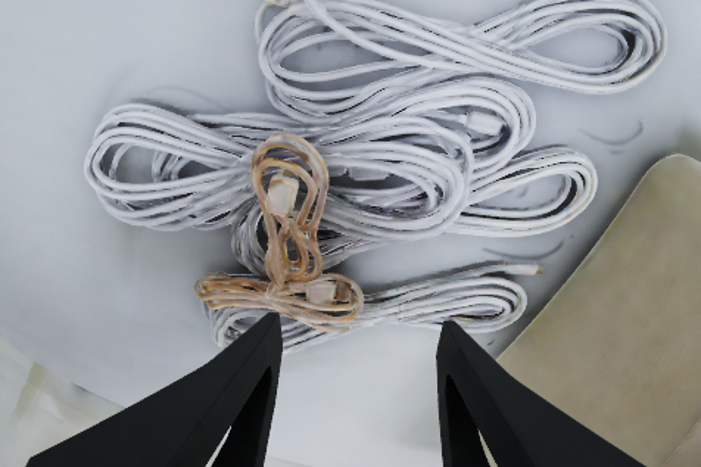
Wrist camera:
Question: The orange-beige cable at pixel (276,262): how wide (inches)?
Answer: 1.0 inches

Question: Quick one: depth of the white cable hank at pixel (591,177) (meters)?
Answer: 0.171 meters

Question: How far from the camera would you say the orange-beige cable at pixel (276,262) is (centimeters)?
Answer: 17.9 centimeters

